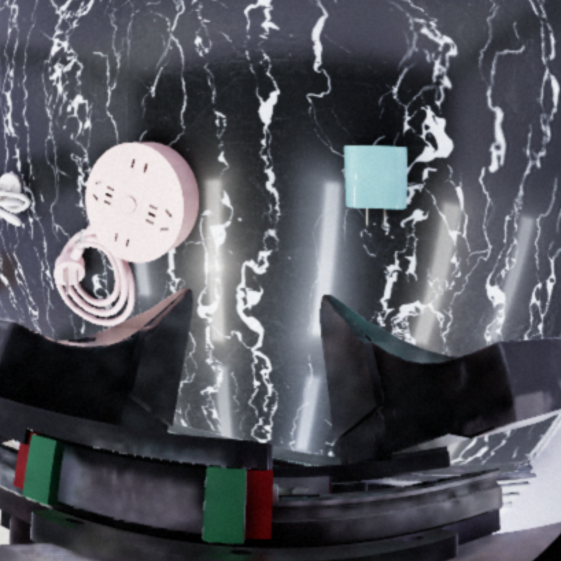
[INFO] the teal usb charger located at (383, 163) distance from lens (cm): 18.5
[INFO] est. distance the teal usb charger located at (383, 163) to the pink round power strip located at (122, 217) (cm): 20.1
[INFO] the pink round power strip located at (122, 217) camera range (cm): 23.0
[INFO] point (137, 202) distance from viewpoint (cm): 22.3
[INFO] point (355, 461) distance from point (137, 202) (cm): 22.7
